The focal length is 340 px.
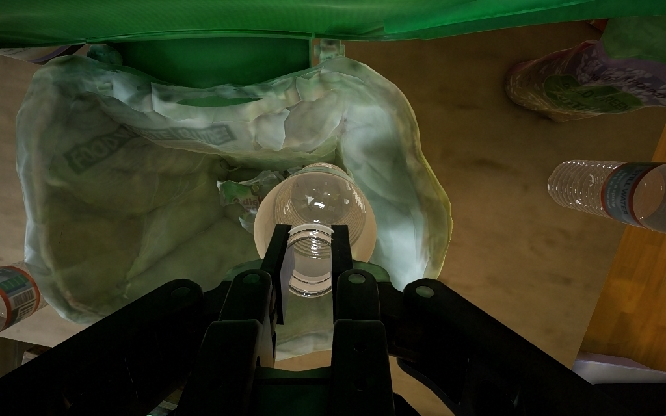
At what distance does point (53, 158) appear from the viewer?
0.210 meters

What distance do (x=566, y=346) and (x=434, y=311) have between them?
1.681ft

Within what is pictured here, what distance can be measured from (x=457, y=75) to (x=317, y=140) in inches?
10.11

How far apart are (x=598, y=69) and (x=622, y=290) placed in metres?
1.556

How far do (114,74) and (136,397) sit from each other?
0.582 feet

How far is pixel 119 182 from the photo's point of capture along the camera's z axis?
0.248 meters

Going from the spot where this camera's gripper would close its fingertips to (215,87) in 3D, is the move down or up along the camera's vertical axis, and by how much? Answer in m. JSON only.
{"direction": "up", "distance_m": 0.085}

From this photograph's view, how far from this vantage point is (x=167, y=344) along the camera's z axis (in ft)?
0.330

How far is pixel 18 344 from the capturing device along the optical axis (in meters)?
1.250

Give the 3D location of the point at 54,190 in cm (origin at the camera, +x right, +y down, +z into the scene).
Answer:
(-17.9, -1.1, 21.6)

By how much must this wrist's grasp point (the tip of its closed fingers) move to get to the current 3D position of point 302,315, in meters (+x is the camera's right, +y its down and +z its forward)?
(-0.016, 0.071, 0.125)

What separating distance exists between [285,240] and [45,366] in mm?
74

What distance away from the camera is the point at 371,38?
176 millimetres

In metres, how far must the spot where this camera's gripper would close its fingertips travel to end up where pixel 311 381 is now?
0.077

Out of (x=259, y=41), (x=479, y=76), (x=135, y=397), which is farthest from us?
(x=479, y=76)

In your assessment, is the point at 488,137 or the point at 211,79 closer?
the point at 211,79

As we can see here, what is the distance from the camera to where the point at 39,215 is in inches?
8.50

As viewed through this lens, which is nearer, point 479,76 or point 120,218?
point 120,218

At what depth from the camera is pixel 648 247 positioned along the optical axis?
1351 millimetres

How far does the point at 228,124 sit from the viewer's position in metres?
0.209

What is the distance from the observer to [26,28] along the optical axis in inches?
6.50

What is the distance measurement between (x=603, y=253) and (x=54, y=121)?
588mm

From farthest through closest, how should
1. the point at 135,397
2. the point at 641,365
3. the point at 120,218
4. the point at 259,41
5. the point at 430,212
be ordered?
the point at 641,365, the point at 120,218, the point at 430,212, the point at 259,41, the point at 135,397

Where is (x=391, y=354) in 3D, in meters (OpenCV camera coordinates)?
(0.017, 0.043, 0.099)

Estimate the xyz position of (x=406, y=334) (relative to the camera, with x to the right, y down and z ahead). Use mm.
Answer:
(21, 36, 96)

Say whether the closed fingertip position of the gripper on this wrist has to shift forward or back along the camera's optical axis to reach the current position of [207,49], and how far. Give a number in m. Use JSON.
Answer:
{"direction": "forward", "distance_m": 0.045}

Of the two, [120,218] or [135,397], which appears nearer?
[135,397]
